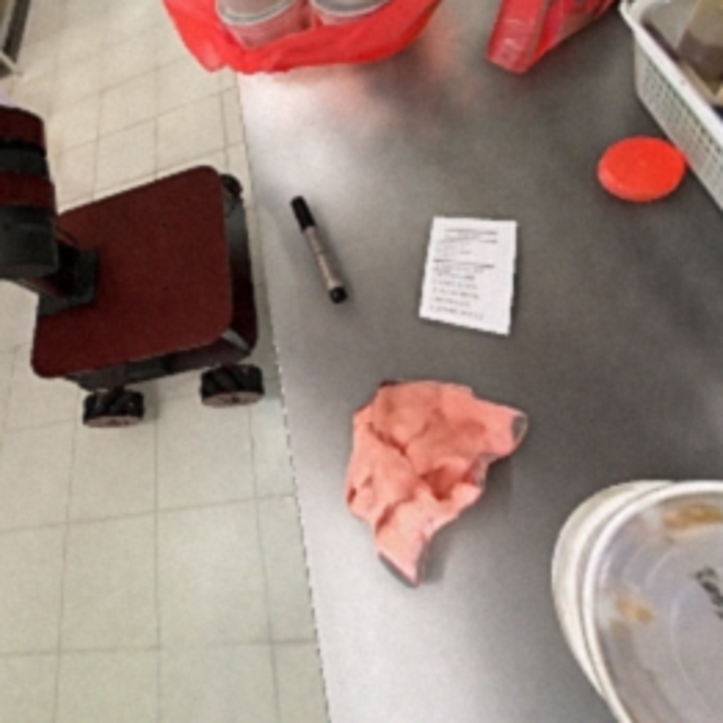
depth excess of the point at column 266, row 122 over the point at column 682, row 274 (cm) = 10.9
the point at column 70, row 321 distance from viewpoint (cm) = 117.4
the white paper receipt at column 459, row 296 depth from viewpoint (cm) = 49.6
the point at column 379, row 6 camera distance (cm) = 50.6
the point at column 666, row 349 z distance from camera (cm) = 47.5
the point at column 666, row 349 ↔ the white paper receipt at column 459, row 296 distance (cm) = 16.2
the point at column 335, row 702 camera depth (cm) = 45.6
